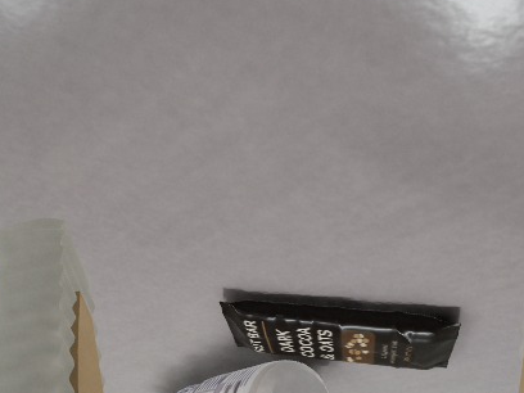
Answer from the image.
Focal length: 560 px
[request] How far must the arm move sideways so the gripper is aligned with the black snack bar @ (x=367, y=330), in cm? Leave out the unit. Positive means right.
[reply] 3.5
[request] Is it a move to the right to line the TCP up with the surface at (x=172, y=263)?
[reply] No
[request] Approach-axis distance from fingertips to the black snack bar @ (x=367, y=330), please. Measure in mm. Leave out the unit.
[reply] 78
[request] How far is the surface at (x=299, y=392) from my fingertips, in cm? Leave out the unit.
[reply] 25.4
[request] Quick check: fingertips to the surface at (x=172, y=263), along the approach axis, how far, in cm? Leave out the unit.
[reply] 10.3
